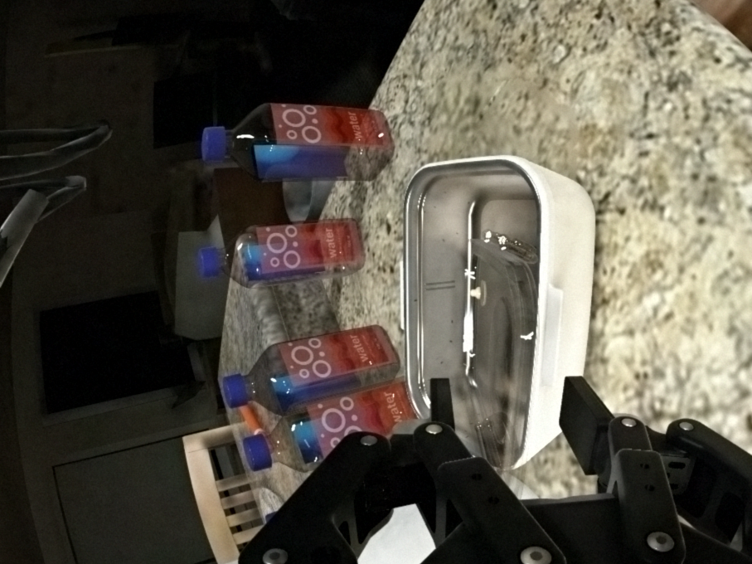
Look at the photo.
Operator: which way to nudge the arm for the spot at pixel (394, 65), left or right
Robot: Left
Operator: Moving forward 0.31 m along where it's aimed, does the hand stay short of the spot at pixel (439, 294)? (Y/N)
Robot: N
Operator: what's the side-to-side gap from the fingers to the spot at pixel (439, 294)
Robot: Left: 0.02 m
Operator: Distance the end effector must still advance to draw level with the spot at pixel (394, 65)?
Robot: 0.28 m
